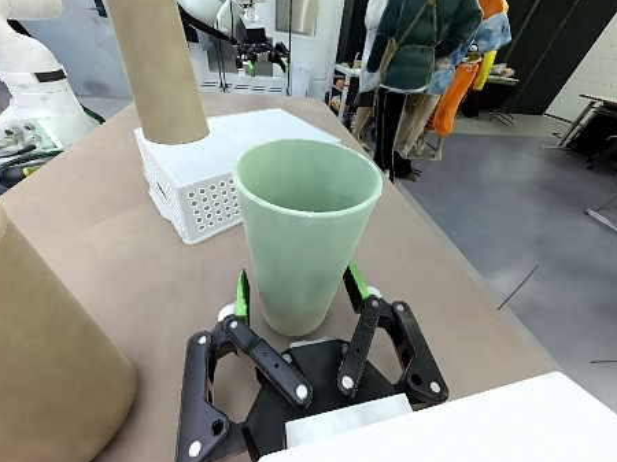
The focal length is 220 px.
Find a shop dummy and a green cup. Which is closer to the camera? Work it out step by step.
Shop dummy: at (427, 23), depth ≈ 144.2 cm
Green cup: at (288, 215), depth ≈ 10.1 cm
Comparison: 10.1 < 144.2
Answer: green cup
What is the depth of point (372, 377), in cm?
13.1
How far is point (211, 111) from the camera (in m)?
0.652
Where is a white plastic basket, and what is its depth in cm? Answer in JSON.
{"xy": [237, 130], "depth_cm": 37.4}
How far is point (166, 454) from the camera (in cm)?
14.5
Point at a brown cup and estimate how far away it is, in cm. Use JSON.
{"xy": [178, 114], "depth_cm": 29.1}
